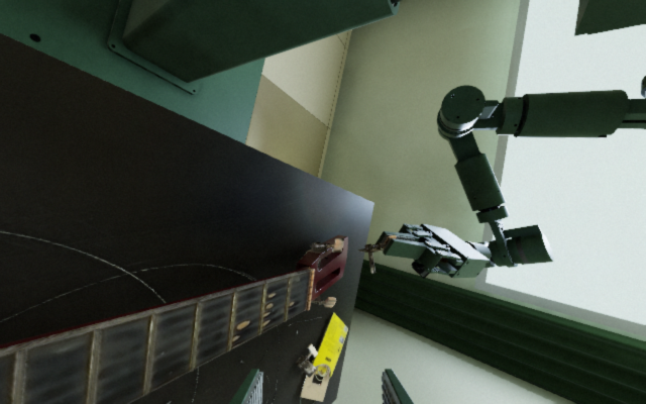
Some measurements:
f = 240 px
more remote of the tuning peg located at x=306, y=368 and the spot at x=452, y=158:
The spot at x=452, y=158.
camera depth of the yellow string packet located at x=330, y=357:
51.6 centimetres.
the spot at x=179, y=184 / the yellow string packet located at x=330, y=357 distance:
47.6 centimetres.
